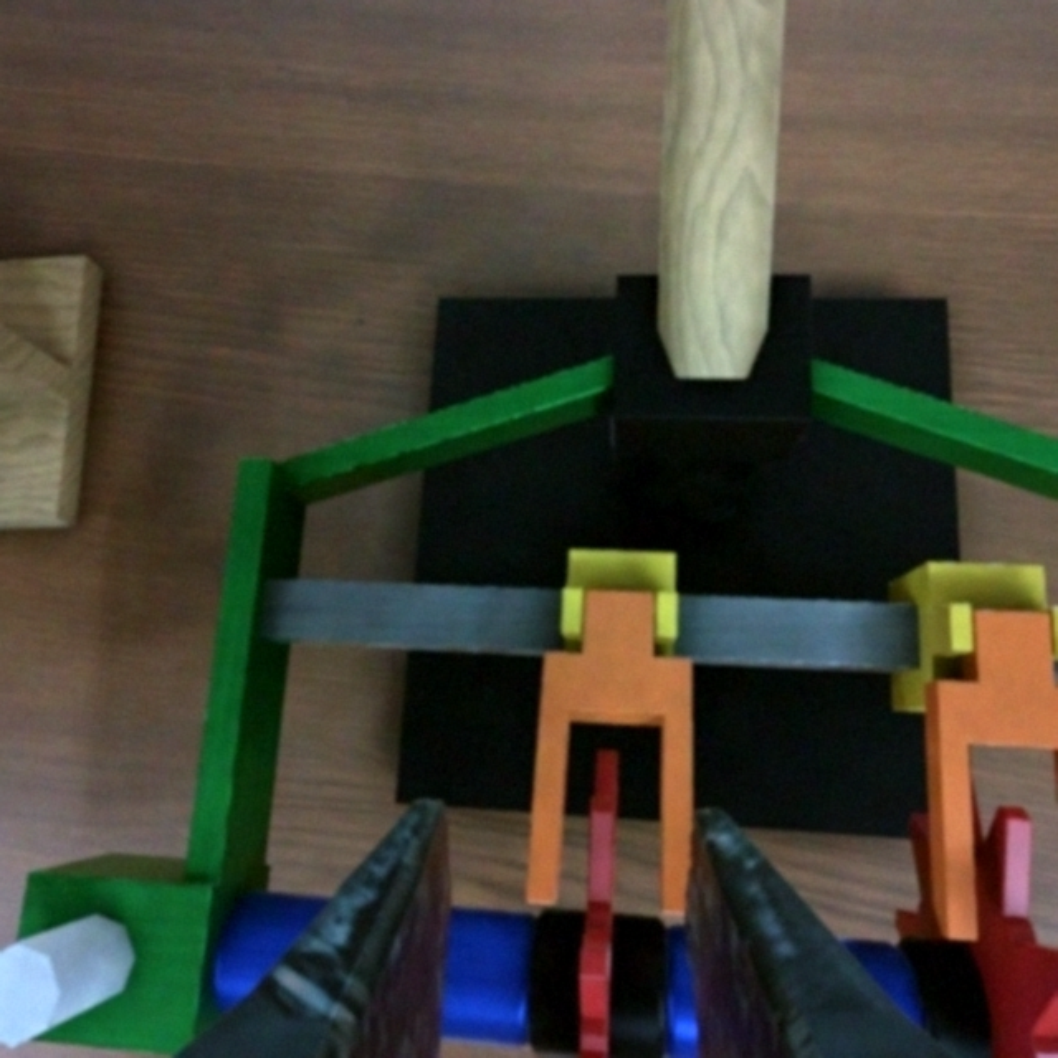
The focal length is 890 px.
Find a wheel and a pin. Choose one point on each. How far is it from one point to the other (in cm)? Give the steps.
Wheel: at (582, 982), depth ≈ 12.8 cm
Pin: at (28, 966), depth ≈ 13.9 cm
Offset in the image plane ≈ 8.6 cm
Depth offset = 13.9 - 12.8 = 1.1 cm
Distance = √(offset in the image plane² + depth offset²) = √(8.6² + 1.1²) = 8.7 cm
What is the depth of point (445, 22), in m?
0.364
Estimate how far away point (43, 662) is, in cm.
32.1
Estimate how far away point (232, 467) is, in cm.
33.0
